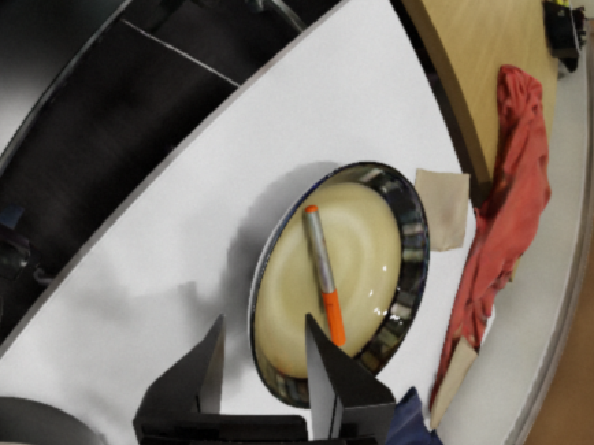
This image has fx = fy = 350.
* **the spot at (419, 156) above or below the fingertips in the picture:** Above
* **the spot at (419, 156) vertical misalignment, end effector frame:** 8 centimetres up
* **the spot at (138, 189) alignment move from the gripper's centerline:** 8 centimetres to the left / 7 centimetres up
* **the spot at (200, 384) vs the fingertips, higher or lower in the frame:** Lower
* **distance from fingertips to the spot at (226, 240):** 8 centimetres
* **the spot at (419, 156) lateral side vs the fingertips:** Right
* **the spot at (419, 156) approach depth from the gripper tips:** 21 centimetres
